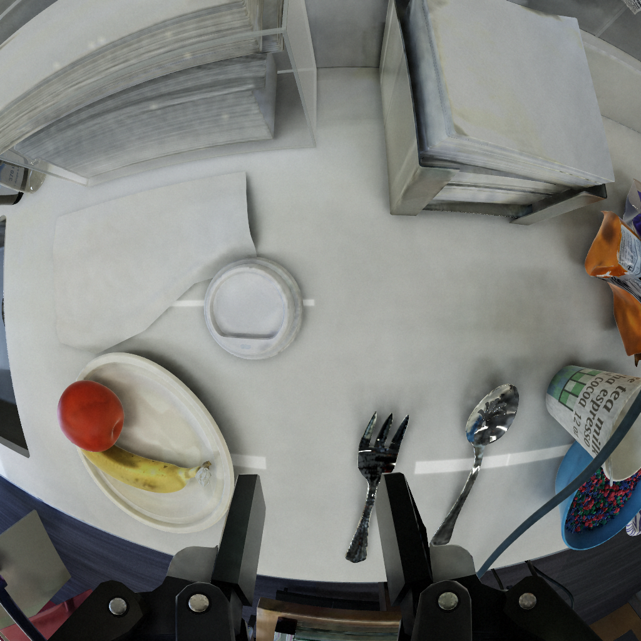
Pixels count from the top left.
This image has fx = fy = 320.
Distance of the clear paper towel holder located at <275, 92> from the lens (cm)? 16.7
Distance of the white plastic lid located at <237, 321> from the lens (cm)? 26.6
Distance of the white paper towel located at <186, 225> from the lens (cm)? 27.4
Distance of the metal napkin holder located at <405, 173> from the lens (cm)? 18.4
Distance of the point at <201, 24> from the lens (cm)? 10.0
